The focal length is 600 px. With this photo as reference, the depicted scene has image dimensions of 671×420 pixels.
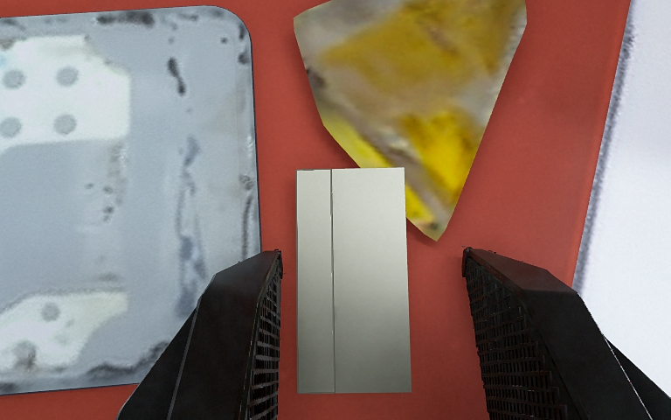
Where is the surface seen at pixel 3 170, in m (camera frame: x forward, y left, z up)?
(0.113, 0.063, 0.007)

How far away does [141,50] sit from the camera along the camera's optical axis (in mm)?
120

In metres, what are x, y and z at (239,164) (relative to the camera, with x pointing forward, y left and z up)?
(0.114, 0.018, 0.009)

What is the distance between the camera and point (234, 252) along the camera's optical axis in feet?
0.358

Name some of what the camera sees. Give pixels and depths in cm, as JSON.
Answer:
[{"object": "pale grey rectangular plate", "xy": [356, 217], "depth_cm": 10.6}]

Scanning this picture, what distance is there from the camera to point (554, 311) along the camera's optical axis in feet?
0.233

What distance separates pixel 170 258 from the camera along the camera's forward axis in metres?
0.108

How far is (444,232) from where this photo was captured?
111 millimetres

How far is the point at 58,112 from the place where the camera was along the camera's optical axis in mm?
116

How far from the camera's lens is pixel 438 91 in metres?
0.112

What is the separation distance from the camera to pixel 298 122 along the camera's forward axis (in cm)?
11.7

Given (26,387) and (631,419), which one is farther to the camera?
(26,387)

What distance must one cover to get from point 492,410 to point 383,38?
6.9 cm

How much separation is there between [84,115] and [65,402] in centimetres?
5.3

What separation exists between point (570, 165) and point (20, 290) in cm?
10.4

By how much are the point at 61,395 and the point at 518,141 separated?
3.75 inches

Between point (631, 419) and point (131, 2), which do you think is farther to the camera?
point (131, 2)

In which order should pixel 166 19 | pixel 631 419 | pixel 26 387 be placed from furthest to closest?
pixel 166 19 > pixel 26 387 > pixel 631 419
